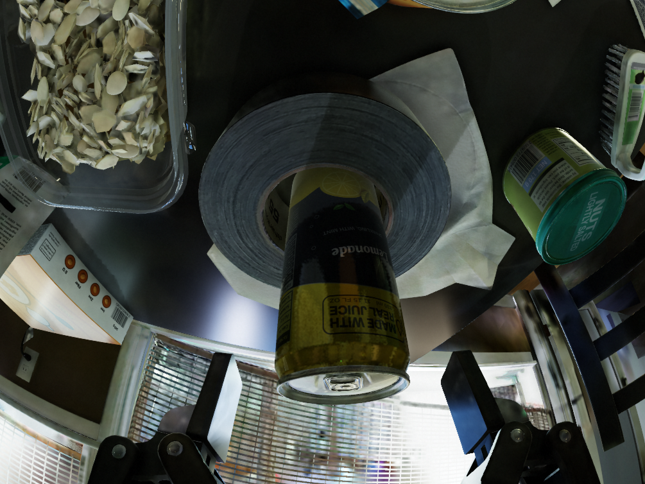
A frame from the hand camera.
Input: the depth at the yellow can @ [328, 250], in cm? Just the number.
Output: 12.3
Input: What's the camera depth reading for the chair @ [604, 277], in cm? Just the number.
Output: 40.0
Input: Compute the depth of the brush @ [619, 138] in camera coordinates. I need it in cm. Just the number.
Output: 13.0
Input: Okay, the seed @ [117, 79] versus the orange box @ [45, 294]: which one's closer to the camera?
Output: seed
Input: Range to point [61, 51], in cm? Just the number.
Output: 8.8
